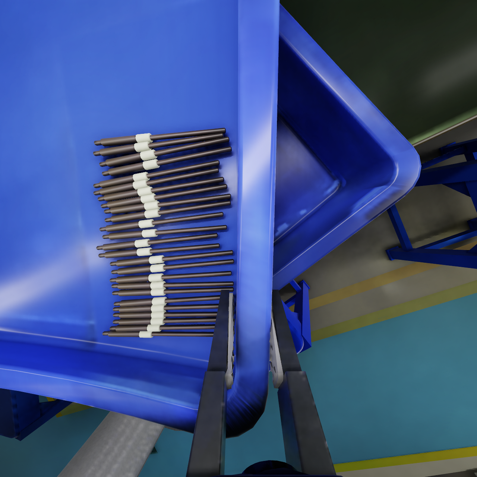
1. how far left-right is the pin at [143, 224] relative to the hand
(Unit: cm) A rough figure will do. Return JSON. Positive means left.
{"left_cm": 7}
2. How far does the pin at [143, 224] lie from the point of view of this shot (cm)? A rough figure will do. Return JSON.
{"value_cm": 13}
